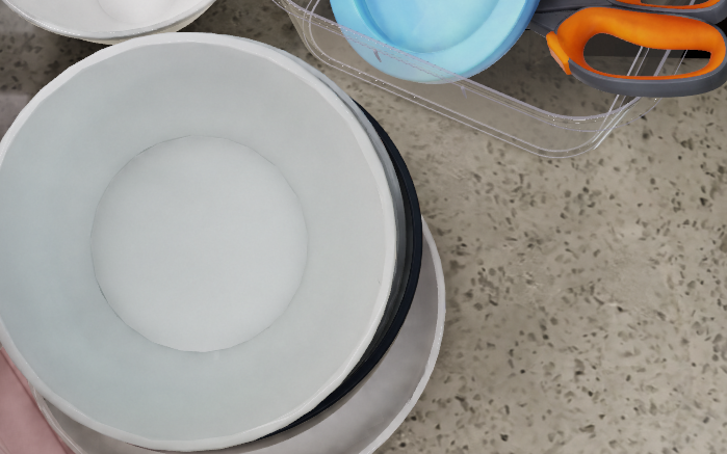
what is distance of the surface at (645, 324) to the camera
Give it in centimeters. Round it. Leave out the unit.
61

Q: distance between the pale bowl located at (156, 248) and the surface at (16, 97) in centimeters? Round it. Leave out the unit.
16

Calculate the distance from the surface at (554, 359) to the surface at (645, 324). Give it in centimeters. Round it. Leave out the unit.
4

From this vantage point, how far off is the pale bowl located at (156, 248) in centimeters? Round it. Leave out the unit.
56

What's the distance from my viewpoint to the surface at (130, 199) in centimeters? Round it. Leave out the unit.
56

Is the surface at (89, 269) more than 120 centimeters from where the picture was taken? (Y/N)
N

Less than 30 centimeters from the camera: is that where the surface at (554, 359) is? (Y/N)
N

